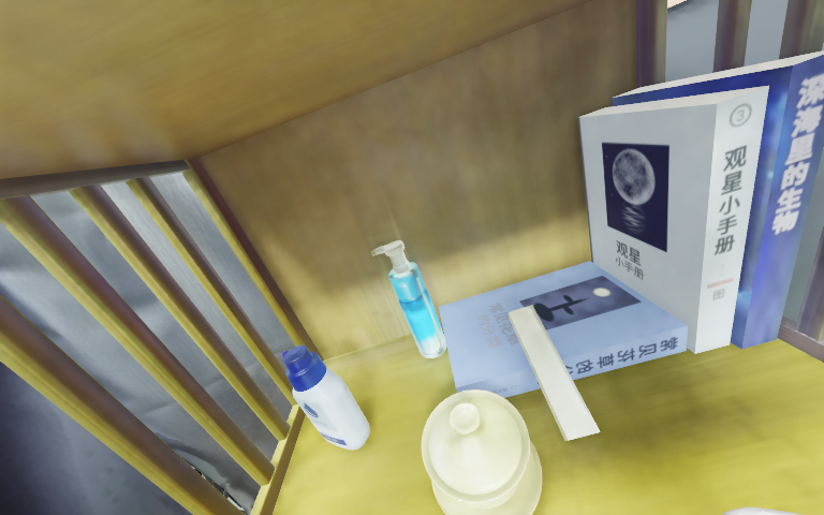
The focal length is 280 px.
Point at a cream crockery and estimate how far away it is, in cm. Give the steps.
Pixel: (461, 451)
Endpoints: (429, 446), (522, 446)
Size in the image = 522 - 429 = 93 px
Actual size ≈ 7.8 cm
Depth = focal length * actual size / size in the image = 280 * 7.8 / 93 = 23.5 cm
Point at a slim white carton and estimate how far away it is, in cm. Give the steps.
Pixel: (558, 385)
Endpoints: (537, 380), (565, 366)
Size in the image = sqrt((565 - 537)^2 + (380 - 366)^2) = 31 px
Actual size ≈ 3.2 cm
Depth = focal length * actual size / size in the image = 280 * 3.2 / 31 = 28.9 cm
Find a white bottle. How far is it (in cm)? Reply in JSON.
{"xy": [346, 425], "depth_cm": 31.3}
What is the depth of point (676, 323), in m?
0.303
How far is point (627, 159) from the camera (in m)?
0.308
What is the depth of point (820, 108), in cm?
20.2
